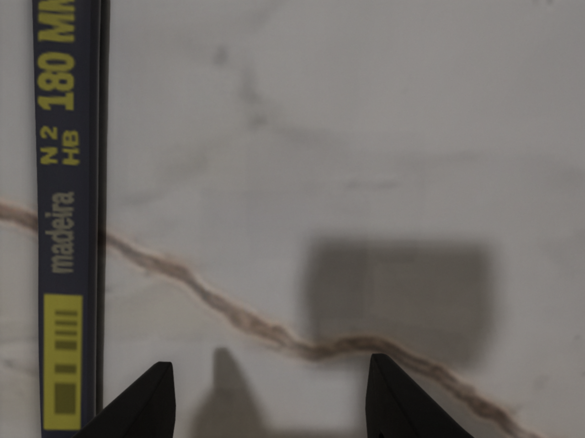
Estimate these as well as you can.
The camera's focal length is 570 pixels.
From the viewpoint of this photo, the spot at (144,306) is 6 in away.
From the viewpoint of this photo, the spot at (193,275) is 6 in away.
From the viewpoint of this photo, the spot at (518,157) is 5 in away.
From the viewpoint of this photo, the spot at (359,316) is 6 in away.
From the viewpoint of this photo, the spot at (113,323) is 6 in away.
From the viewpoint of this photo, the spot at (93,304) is 5 in away.
